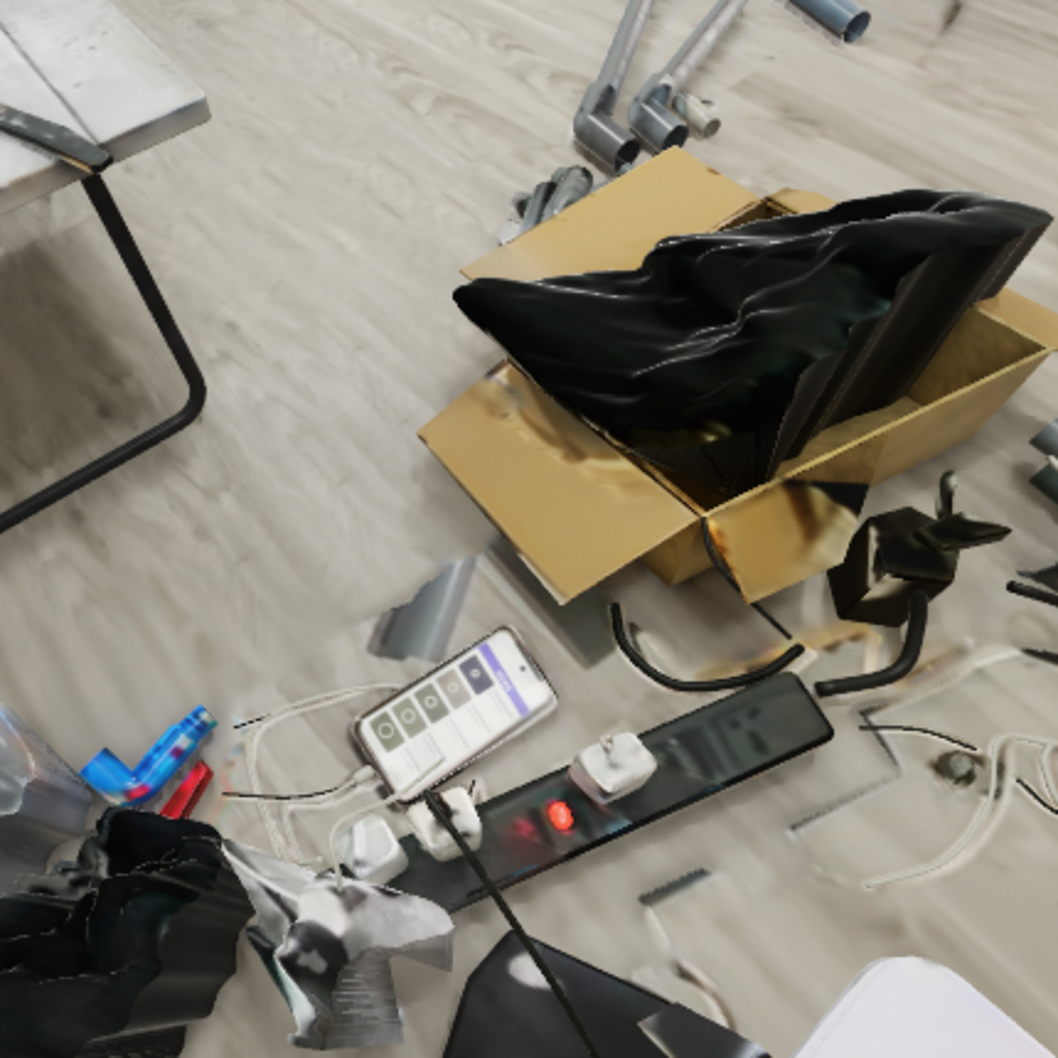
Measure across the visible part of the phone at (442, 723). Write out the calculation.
Real span ≈ 14.9 cm
Endpoints: (374, 766), (536, 664)
Span in the image = √((536 − 374)² + (766 − 664)²) = 191 px
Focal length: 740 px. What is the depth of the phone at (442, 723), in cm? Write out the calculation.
Depth = focal length × real span / span in the image = 740 × 14.9 / 191 = 57.7 cm
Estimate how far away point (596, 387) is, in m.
0.556
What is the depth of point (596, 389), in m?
0.555
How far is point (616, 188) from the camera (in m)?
0.710
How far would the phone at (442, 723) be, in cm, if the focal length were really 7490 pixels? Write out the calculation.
Depth = focal length × real span / span in the image = 7490 × 14.9 / 191 = 584.3 cm
